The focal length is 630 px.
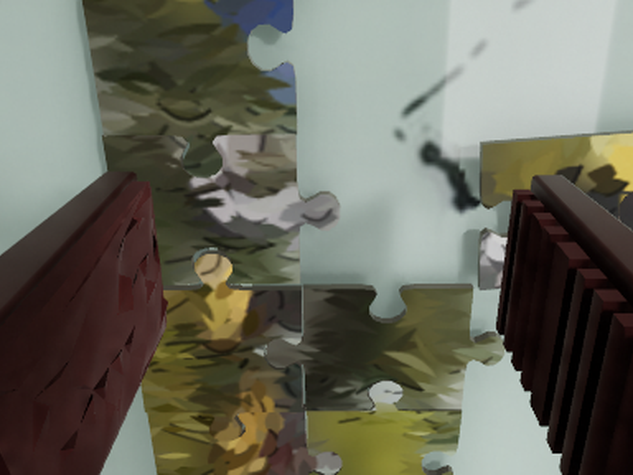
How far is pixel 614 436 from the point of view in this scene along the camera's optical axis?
4.9cm

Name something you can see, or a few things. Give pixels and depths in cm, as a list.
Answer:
- olive puzzle strip [144, 51]: 9.8 cm

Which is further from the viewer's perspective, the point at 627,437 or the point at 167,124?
the point at 167,124

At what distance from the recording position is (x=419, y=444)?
129 mm

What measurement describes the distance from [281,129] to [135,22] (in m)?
0.03

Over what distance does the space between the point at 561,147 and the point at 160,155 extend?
66mm

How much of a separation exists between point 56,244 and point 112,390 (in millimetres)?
16

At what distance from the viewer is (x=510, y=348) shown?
79mm

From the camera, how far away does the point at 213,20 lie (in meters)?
0.10

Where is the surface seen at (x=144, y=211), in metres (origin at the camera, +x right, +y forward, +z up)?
(-0.020, 0.075, 0.003)

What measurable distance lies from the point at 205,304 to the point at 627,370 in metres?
0.08

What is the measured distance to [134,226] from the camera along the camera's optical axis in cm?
7.0

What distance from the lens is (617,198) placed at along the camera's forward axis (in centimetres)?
10.6

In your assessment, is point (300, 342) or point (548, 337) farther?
point (300, 342)

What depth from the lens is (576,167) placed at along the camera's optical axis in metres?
0.10

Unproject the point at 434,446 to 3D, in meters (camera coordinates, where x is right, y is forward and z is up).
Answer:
(0.024, 0.129, -0.043)

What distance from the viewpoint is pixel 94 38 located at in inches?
3.83

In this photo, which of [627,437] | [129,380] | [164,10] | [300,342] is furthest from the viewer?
[300,342]
